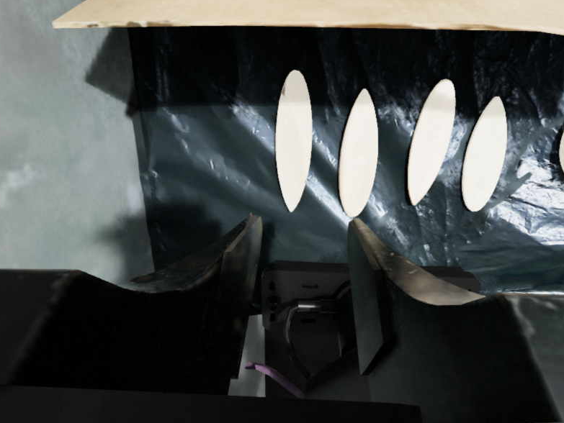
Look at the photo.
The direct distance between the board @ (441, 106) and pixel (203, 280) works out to 232 millimeters.
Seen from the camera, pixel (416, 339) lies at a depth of 63 millimeters.
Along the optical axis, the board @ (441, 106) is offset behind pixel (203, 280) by 148 millimeters.
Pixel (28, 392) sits 32 millimeters from the camera.
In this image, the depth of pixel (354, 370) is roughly 180 millimeters.
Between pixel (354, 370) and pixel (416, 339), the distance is 134 millimeters.
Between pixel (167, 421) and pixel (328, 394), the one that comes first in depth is pixel (167, 421).
